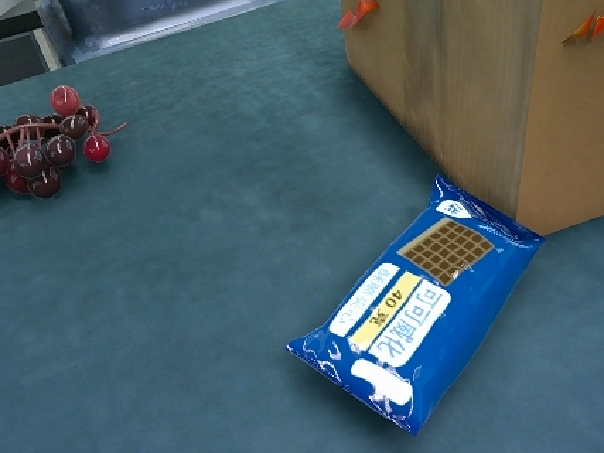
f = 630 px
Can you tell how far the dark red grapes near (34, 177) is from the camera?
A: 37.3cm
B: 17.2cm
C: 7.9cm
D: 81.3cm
A: 37.3cm
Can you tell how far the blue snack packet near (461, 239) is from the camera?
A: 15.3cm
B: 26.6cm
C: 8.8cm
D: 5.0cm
B: 26.6cm
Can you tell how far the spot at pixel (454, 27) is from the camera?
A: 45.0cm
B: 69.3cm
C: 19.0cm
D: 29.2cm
D: 29.2cm
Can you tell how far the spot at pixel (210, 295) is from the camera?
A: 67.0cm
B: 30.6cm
B: 30.6cm
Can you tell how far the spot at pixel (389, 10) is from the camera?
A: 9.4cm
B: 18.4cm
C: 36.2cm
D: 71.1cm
C: 36.2cm
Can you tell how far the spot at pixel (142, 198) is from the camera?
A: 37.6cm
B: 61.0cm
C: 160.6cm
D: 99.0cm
A: 37.6cm
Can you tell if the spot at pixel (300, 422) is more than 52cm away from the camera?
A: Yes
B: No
B: No
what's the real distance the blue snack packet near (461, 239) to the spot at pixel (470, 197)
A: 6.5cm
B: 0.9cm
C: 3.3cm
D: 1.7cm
C: 3.3cm
